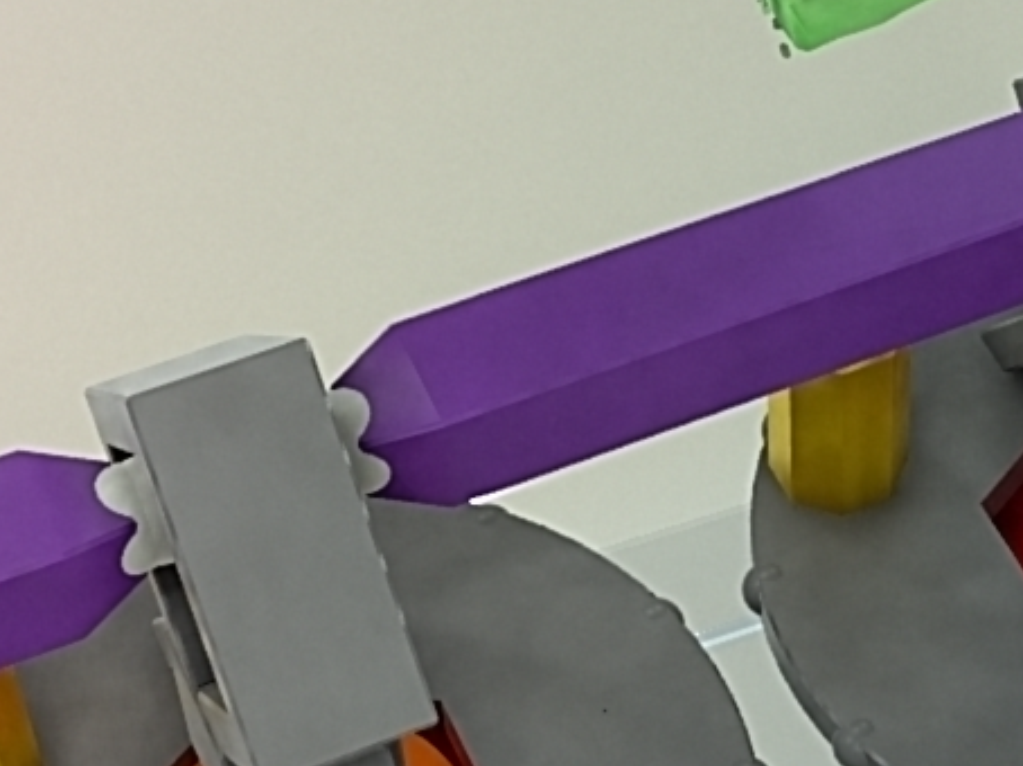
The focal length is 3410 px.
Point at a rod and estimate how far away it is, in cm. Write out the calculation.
Location: (717, 298)
Opposite edges: (719, 211), (780, 391)
Size in pixels = √((780 − 719)² + (391 − 211)²) = 190 px
Physical size ≈ 1.2 cm
Distance = focal length × physical size ÷ size in pixels = 3410 × 1.2 ÷ 190 = 21.5 cm
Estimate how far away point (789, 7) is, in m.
0.159
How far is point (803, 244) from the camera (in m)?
0.219
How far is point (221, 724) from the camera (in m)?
0.215
